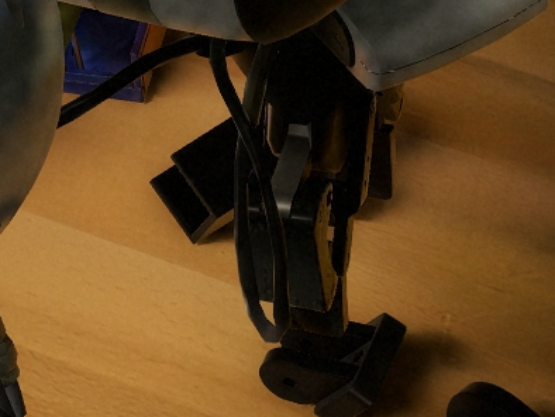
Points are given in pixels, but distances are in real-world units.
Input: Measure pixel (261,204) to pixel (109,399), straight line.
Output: The actual distance between pixel (261,204) and pixel (109,399) is close to 194mm.
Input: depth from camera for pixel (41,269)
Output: The z-distance from the camera to pixel (41,269) is 1262mm.
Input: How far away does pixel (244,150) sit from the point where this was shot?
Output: Pixel (244,150) has a depth from the camera of 991mm.
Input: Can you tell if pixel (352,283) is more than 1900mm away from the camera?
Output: No
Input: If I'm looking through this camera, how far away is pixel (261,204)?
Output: From the lens, pixel (261,204) is about 1052mm away.
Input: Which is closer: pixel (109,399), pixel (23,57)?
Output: Comparing pixel (109,399) and pixel (23,57), the smaller distance from the camera belongs to pixel (23,57).
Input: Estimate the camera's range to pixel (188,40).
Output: Looking through the camera, pixel (188,40) is about 930mm away.
